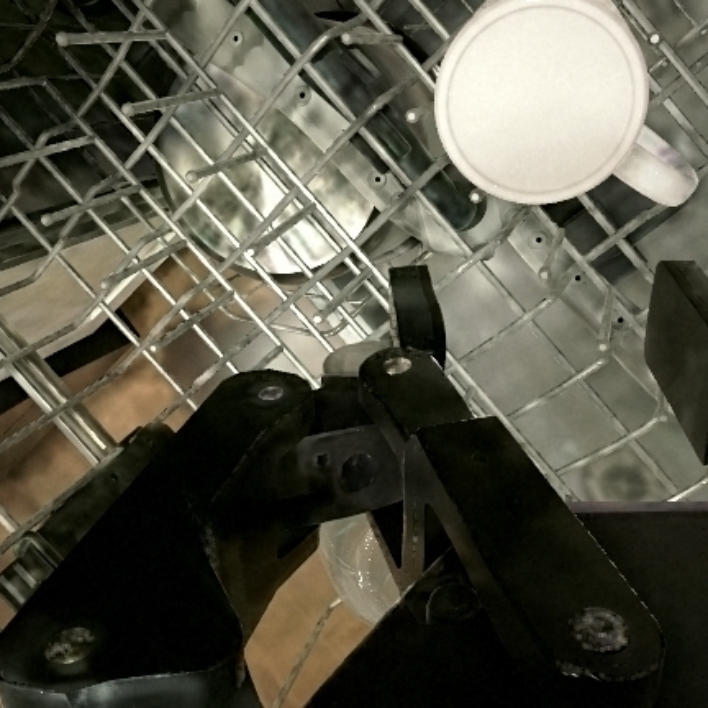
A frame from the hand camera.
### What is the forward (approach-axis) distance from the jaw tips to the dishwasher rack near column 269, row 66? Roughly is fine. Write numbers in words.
thirty-five centimetres

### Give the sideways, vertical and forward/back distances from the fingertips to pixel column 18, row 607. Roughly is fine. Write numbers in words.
left: twenty centimetres, down: twenty-five centimetres and forward: sixteen centimetres

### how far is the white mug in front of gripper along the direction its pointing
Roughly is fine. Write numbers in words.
nineteen centimetres

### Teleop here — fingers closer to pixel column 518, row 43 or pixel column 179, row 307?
pixel column 518, row 43

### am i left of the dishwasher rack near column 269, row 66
nope

